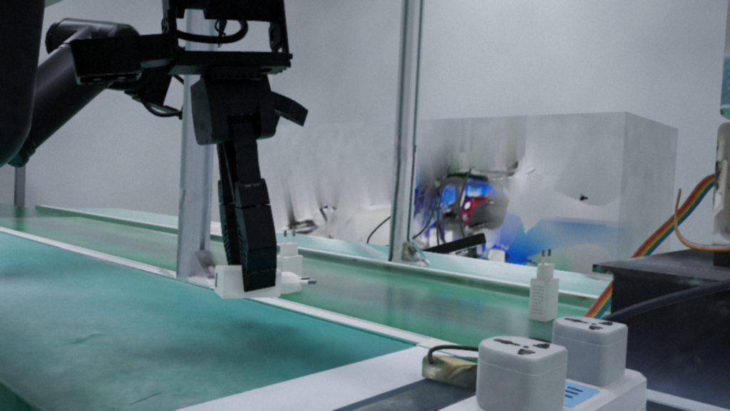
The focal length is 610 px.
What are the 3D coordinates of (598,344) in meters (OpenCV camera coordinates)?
(0.128, 0.076, 0.335)

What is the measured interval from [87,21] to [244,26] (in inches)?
15.97

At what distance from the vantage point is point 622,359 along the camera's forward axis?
352mm

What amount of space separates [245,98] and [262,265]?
140 mm

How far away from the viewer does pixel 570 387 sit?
1.093ft

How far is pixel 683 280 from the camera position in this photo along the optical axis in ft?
1.390

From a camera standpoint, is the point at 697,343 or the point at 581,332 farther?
the point at 697,343

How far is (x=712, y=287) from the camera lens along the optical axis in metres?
0.386

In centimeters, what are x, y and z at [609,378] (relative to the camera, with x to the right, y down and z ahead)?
(13.5, 9.6, 33.9)

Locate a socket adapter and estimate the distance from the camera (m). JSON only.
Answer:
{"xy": [592, 344], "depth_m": 0.337}

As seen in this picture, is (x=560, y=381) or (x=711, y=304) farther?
(x=711, y=304)

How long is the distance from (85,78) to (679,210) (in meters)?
0.583

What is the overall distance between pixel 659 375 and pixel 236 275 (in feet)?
1.116

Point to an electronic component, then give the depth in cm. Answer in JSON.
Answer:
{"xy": [443, 369], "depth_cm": 42.7}

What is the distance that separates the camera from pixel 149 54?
483 mm

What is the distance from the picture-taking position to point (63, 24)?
0.836 metres

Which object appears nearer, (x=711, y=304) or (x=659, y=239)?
(x=711, y=304)

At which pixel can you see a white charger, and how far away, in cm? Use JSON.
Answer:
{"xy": [232, 275], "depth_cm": 52.9}

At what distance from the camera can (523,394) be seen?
276mm

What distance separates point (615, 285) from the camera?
0.457 metres
